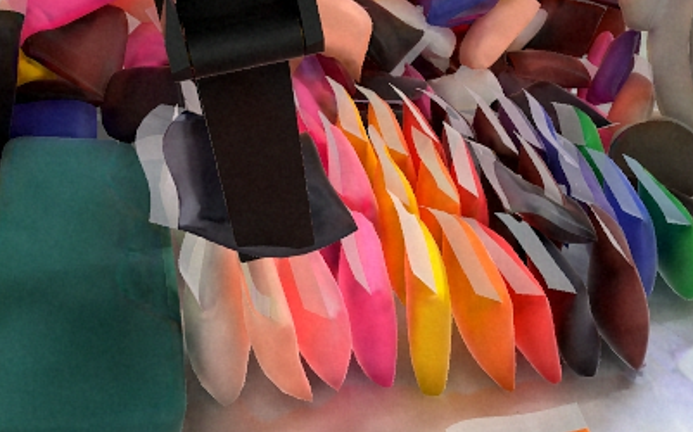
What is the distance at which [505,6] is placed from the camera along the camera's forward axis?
488 millimetres

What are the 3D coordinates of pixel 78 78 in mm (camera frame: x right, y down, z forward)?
(-122, -63, 367)

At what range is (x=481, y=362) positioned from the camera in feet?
1.07

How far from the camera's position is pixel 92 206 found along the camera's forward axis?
31.7 centimetres

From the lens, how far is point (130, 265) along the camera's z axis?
11.54 inches

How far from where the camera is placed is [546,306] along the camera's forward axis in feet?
1.02

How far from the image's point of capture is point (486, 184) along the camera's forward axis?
375mm

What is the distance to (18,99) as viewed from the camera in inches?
14.26

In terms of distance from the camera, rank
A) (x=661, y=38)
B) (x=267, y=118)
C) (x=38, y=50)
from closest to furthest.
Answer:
(x=267, y=118)
(x=38, y=50)
(x=661, y=38)

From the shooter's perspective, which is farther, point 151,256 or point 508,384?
point 508,384

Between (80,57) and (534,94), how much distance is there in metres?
0.27

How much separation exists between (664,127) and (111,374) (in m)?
0.36

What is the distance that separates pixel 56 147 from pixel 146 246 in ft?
0.25

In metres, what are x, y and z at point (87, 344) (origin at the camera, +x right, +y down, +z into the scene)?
(-0.083, 0.041, 0.258)

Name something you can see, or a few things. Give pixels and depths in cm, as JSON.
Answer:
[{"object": "teal green block", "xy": [71, 247], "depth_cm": 29.4}]

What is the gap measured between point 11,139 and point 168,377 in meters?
0.16

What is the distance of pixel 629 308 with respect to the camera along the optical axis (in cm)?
33.5

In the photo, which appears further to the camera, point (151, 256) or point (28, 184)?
point (28, 184)
